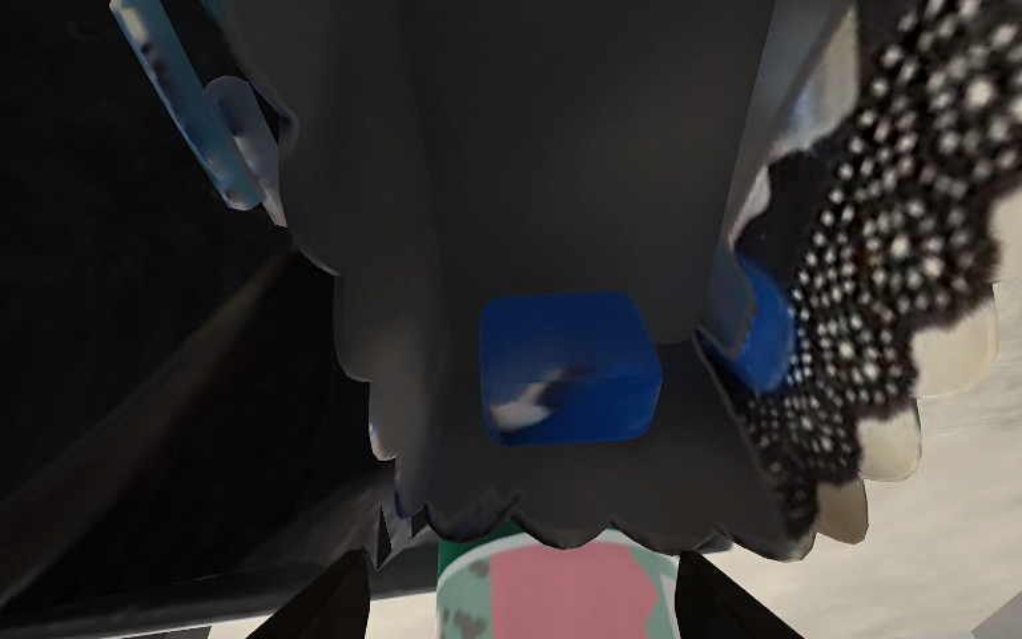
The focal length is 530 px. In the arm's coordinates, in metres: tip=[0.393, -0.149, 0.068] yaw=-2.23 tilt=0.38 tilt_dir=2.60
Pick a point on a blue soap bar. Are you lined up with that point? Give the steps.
Blue soap bar: at (532, 366)
Spot straight below the gripper: (510, 370)
Offset right in the picture ≈ 0.006 m
Offset up in the picture ≈ 0.001 m
Picture right, in the arm's axes = (cos(yaw), sin(yaw)) = (cos(-2.23), sin(-2.23)) = (-0.612, -0.790)
Picture up, in the arm's axes = (-sin(yaw), cos(yaw)) = (0.790, -0.612)
Move = offset right · picture right + offset up · picture up = 0.006 · (-0.612, -0.790) + 0.001 · (0.790, -0.612) = (-0.003, -0.005) m
New position = tip + move = (0.393, -0.149) + (-0.003, -0.005) = (0.390, -0.154) m
Length of the move = √((-0.003)² + (-0.005)²) = 0.006 m
Lined up (within 0.02 m)? 0.006 < 0.02, so yes
